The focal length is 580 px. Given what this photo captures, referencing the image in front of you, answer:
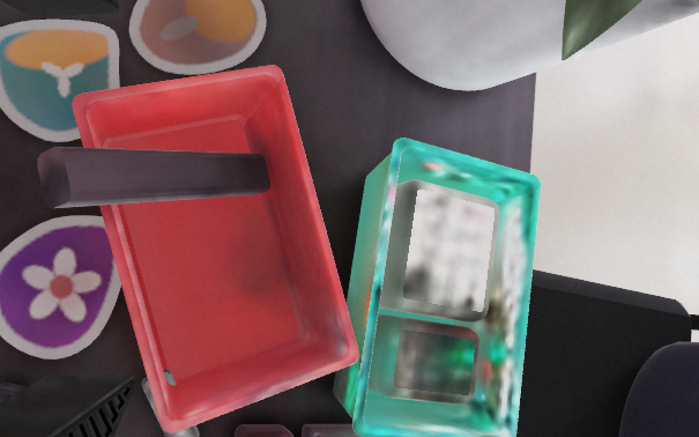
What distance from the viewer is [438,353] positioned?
0.995ft

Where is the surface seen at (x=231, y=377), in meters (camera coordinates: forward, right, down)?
(0.281, -0.057, 0.077)

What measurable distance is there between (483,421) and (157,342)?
0.586ft

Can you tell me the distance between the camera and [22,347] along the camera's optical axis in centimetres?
26.9

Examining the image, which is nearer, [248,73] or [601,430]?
[248,73]

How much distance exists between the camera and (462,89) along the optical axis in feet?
1.194

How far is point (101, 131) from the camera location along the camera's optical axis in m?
0.273

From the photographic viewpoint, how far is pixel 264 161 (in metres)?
0.304

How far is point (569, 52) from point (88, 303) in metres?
0.239

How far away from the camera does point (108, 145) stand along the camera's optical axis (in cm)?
28.9

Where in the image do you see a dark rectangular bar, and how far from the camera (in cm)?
(94,179), 21.5 cm

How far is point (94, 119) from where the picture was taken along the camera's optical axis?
25.5 centimetres

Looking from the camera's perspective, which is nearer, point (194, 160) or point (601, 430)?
point (194, 160)

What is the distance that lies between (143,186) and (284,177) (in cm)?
7.5

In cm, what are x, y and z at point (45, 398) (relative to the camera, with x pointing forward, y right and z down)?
(15.8, -8.2, 4.9)

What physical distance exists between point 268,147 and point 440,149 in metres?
0.089

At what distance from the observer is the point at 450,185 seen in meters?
0.344

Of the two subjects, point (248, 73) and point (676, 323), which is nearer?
point (248, 73)

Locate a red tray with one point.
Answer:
(260,330)
